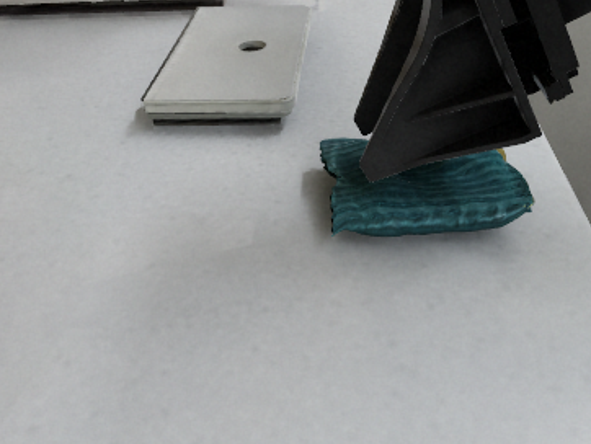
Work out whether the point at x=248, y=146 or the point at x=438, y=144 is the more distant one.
The point at x=248, y=146
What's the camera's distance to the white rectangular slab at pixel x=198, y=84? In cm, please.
Around 44.1 cm
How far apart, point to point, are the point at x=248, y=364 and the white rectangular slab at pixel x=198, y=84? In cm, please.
Around 23.1 cm
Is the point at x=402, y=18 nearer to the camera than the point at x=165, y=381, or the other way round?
The point at x=165, y=381
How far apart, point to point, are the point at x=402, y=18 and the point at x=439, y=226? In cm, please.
Around 10.2 cm
